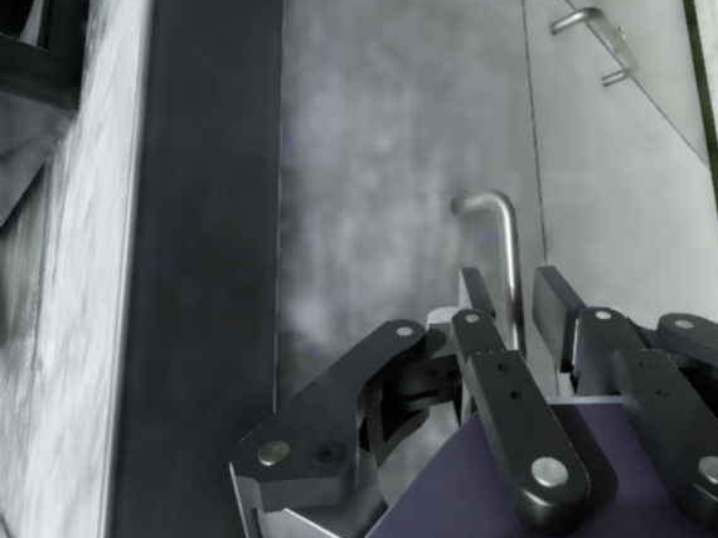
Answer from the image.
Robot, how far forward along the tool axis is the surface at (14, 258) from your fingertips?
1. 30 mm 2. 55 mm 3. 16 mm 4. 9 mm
2
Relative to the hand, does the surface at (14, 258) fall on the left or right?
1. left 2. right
1
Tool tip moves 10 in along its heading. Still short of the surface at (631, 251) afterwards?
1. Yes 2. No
2
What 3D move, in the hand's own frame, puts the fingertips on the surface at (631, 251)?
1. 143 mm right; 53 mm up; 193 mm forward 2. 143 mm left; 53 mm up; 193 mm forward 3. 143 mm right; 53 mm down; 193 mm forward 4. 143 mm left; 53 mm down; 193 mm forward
3
